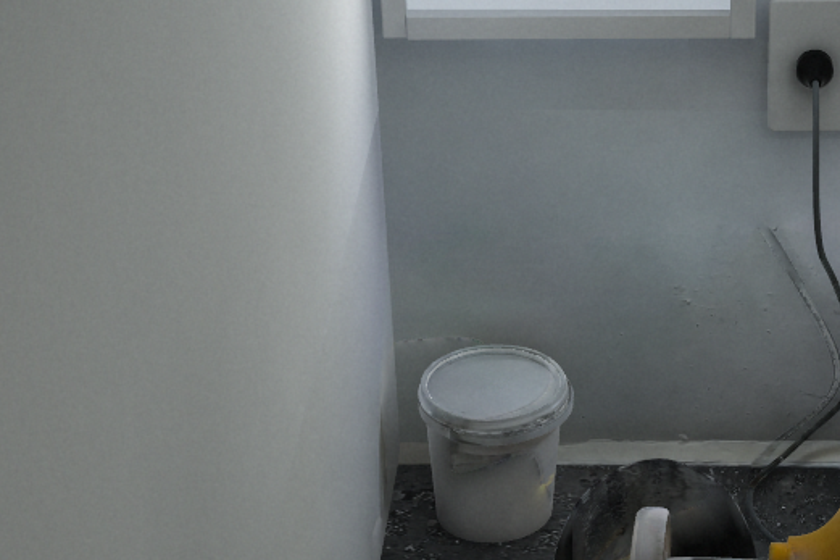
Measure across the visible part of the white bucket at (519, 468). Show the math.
Physical size ≈ 10.6 cm
Edges: (432, 477), (557, 456)
Size in pixels = √((557 - 432)² + (477 - 456)²) = 127 px
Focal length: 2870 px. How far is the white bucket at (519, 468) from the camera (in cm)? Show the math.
Depth = focal length · physical size / size in pixels = 2870 · 10.6 / 127 = 239.5 cm
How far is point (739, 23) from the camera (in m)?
2.29
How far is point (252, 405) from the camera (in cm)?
173.6
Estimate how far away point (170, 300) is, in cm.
147.8
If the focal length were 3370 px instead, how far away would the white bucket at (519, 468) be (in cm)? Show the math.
Depth = focal length · physical size / size in pixels = 3370 · 10.6 / 127 = 281.3 cm
